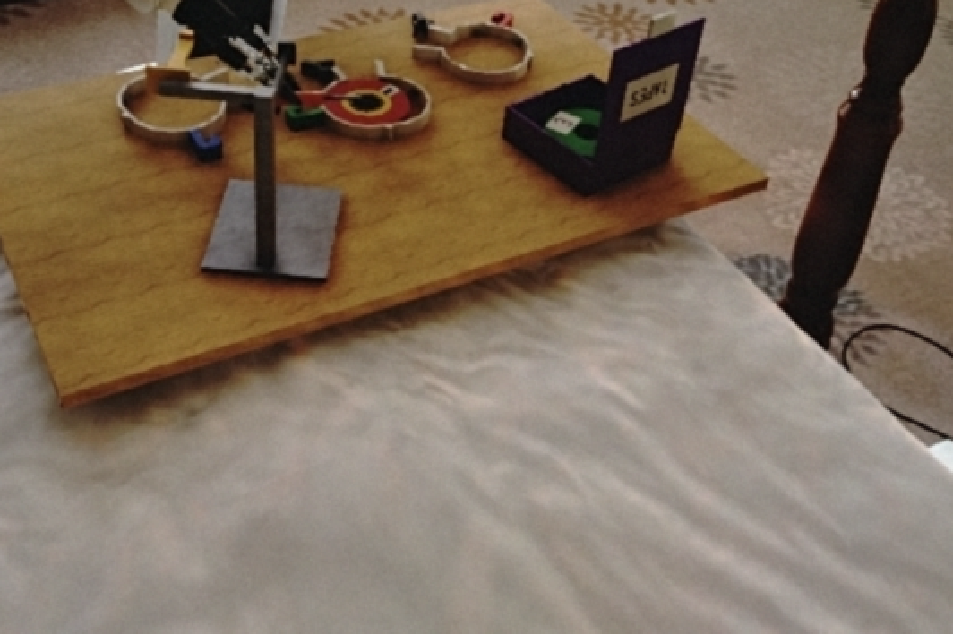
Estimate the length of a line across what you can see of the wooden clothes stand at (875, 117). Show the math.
Physical span: about 8.2 cm
Endpoints: (840, 106), (902, 127)
Apparent span = sqrt((902 - 840)^2 + (127 - 106)^2) = 65 px
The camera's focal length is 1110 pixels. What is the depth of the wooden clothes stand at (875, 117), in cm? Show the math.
Distance = focal length * physical span / apparent span = 1110 * 8.2 / 65 = 140.0 cm
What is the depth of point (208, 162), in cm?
150.7
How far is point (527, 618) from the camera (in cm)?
107.2
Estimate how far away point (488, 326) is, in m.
1.397
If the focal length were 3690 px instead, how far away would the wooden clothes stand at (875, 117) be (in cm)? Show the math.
Distance = focal length * physical span / apparent span = 3690 * 8.2 / 65 = 465.5 cm
